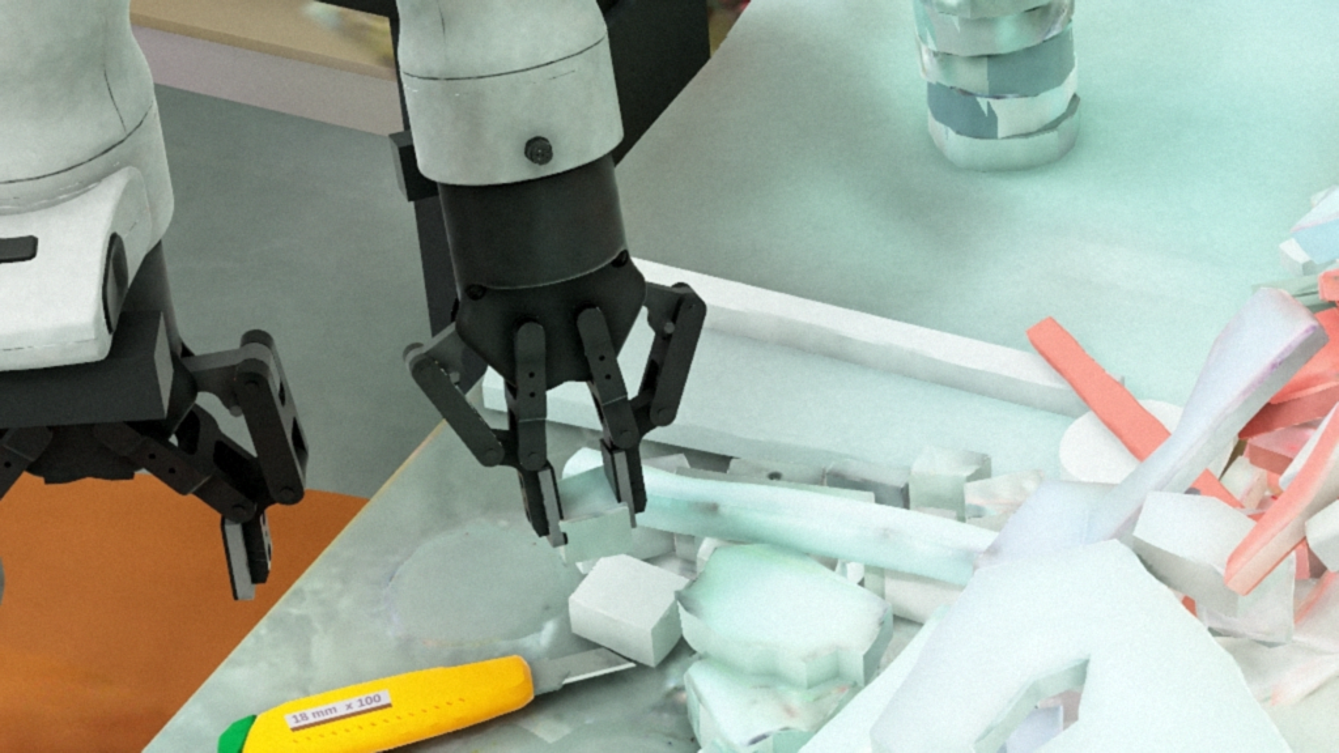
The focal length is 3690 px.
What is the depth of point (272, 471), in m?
1.277
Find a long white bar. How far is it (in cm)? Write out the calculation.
Pixel: (940, 368)
Edges: (854, 363), (866, 313)
Size in pixels = √((866 − 854)² + (363 − 313)²) = 51 px
True size ≈ 2.6 cm
Distance = focal length × true size ÷ size in pixels = 3690 × 2.6 ÷ 51 = 188.1 cm
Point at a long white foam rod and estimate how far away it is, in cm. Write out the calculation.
Pixel: (870, 526)
Edges: (810, 552), (821, 494)
Size in pixels = √((821 − 810)² + (552 − 494)²) = 59 px
True size ≈ 2.7 cm
Distance = focal length × true size ÷ size in pixels = 3690 × 2.7 ÷ 59 = 168.9 cm
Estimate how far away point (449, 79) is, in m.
1.512
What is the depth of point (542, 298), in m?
1.570
